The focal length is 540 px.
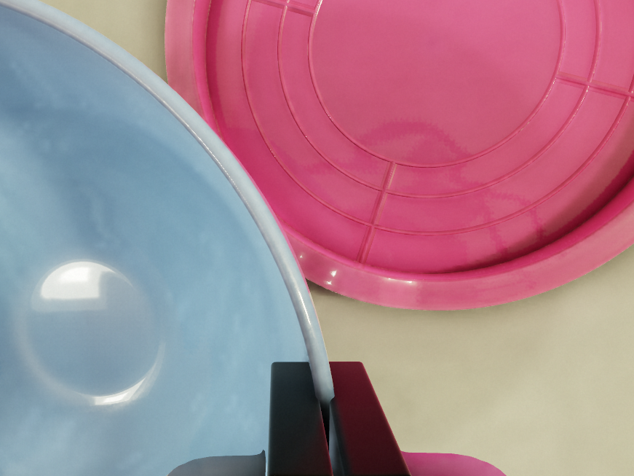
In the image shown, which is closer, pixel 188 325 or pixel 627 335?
pixel 188 325

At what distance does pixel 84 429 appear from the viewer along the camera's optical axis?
6.03 inches

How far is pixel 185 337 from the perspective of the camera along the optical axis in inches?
5.84

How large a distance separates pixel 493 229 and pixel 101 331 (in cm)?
13.0

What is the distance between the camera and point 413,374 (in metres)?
0.197

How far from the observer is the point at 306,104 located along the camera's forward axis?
0.619 feet

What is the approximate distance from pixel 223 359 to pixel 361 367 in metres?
0.062

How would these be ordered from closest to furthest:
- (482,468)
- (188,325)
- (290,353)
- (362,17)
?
(482,468)
(290,353)
(188,325)
(362,17)

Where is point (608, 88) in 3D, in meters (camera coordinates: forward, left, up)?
(0.180, -0.093, 0.048)

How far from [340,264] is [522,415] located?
3.41 inches

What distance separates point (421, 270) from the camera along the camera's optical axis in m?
0.190

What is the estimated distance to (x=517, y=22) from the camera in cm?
18.1

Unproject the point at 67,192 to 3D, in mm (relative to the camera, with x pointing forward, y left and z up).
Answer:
(143, 69, 12)

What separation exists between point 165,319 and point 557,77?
14.6cm

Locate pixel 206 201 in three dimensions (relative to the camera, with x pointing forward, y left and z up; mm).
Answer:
(130, 27, 9)

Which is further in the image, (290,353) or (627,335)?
(627,335)

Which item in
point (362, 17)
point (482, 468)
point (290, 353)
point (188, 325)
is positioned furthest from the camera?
point (362, 17)

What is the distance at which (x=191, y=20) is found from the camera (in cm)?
17.5

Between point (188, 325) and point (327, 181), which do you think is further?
point (327, 181)

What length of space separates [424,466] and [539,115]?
0.490 ft

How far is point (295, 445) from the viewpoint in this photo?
0.064 meters

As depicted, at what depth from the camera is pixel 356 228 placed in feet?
0.625

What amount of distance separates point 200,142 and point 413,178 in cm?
12.3
